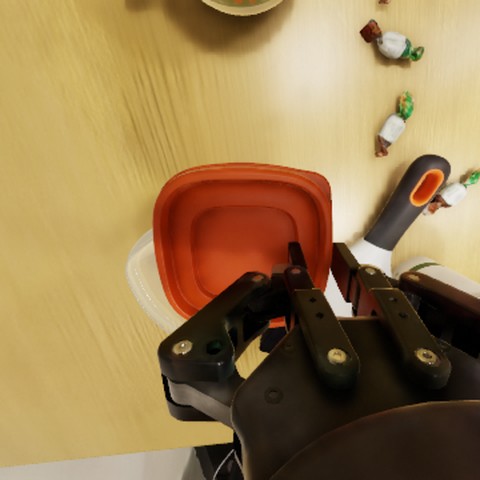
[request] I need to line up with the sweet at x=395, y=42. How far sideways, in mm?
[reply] Something like 80 mm to the right.
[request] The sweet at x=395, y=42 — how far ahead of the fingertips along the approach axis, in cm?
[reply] About 11.3 cm.
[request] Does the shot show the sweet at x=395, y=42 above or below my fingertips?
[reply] The sweet at x=395, y=42 appears above the fingertips in the shot.
